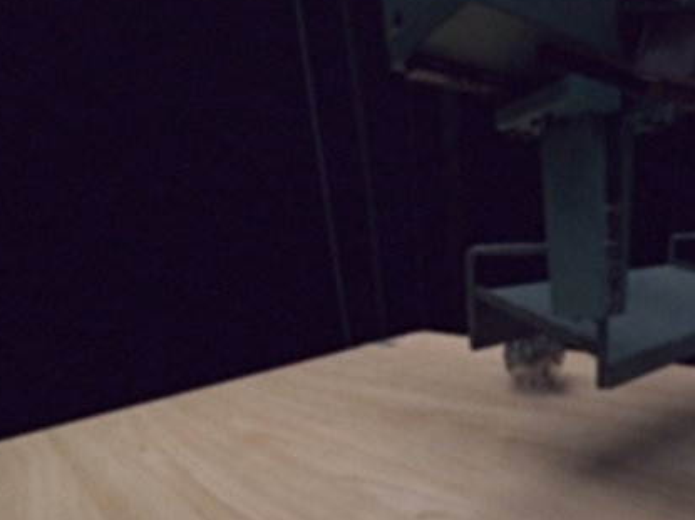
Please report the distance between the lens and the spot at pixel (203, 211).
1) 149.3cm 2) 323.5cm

1) 149.3cm

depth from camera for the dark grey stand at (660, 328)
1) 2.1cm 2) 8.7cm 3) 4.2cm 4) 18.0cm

4) 18.0cm

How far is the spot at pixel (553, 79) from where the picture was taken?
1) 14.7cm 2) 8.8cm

1) 14.7cm

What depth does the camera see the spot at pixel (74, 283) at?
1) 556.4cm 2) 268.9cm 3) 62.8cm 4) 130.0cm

4) 130.0cm

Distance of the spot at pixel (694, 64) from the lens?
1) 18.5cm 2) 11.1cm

2) 11.1cm

